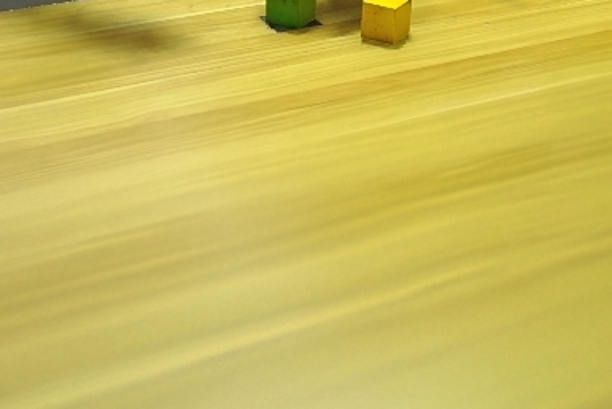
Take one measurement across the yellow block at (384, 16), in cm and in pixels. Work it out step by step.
Real span ≈ 5.1 cm
Endpoints: (362, 15), (409, 19)
Span in pixels = √((409 − 362)² + (19 − 15)²) = 47 px
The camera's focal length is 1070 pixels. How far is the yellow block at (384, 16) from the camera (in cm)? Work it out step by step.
Depth = focal length × real span / span in pixels = 1070 × 5.1 / 47 = 116.1 cm
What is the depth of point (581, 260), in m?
0.756
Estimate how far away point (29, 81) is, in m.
1.002
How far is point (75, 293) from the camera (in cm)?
71.1
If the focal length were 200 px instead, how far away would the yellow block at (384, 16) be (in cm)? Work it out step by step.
Depth = focal length × real span / span in pixels = 200 × 5.1 / 47 = 21.7 cm
